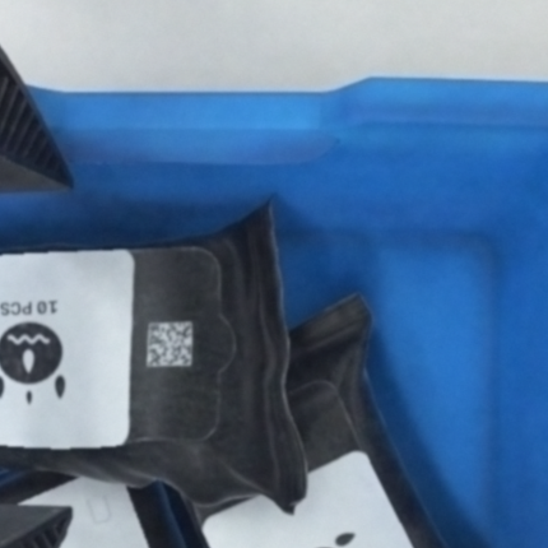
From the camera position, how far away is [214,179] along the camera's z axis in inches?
8.03

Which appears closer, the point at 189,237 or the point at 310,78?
the point at 189,237

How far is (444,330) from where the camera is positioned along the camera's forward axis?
0.24 meters

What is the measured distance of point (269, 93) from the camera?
0.604 ft

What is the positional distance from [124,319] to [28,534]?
0.06 meters

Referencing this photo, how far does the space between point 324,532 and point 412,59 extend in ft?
0.53

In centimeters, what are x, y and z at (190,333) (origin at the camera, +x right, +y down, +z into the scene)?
(-2.2, 1.6, 18.9)

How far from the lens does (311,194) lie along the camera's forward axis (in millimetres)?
209

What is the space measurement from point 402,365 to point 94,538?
11.2cm

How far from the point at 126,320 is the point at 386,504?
9.1 cm

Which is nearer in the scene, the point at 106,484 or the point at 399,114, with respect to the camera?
the point at 399,114

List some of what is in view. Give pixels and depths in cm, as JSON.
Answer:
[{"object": "black packet", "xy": [129, 367], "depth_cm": 19.0}]

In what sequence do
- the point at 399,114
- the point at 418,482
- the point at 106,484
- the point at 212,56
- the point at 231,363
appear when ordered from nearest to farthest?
the point at 399,114, the point at 231,363, the point at 106,484, the point at 418,482, the point at 212,56

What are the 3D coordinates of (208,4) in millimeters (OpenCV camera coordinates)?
(-23, -96, 258)

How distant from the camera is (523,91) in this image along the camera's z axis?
166 millimetres

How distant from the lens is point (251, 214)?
0.21 m

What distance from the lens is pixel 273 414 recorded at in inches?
7.37

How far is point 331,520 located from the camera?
0.653 ft
